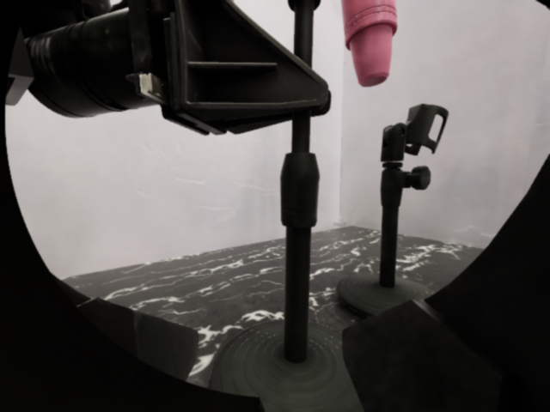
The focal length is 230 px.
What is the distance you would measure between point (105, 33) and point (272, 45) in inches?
4.00

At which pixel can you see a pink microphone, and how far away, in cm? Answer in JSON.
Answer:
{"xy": [371, 33], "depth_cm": 13.4}

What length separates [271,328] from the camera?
19.3 cm

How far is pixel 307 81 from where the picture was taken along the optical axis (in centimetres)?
13.0

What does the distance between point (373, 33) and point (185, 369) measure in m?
0.19

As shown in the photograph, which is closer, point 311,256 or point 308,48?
point 308,48

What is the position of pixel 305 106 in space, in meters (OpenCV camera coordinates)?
(0.017, -0.056, 0.131)

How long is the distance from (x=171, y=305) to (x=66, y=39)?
245mm

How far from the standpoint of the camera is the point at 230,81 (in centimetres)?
13.8

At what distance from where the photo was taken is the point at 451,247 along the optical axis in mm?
484

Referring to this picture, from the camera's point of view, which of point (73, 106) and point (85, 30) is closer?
point (85, 30)

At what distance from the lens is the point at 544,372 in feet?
0.10

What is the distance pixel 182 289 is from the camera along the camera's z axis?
0.30 metres

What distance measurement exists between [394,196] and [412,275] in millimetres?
164

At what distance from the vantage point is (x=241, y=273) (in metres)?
0.35

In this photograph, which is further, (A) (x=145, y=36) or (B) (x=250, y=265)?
(B) (x=250, y=265)

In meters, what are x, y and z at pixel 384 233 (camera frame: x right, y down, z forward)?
(0.120, 0.030, 0.254)

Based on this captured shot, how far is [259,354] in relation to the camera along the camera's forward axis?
15.9 centimetres
